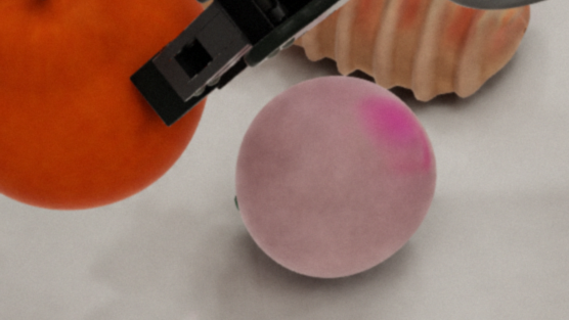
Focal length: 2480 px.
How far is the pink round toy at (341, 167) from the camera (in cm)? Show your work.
Actual size ~ 6.6 cm
Opposite edges: (261, 248), (405, 104)
Size in the image = sqrt((405 - 261)**2 + (248 - 104)**2) = 204 px
Distance from the camera = focal length * actual size / size in the image = 2480 * 6.6 / 204 = 80.2 cm
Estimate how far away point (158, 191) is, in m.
0.85
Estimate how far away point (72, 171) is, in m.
0.72
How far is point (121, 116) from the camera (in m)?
0.71
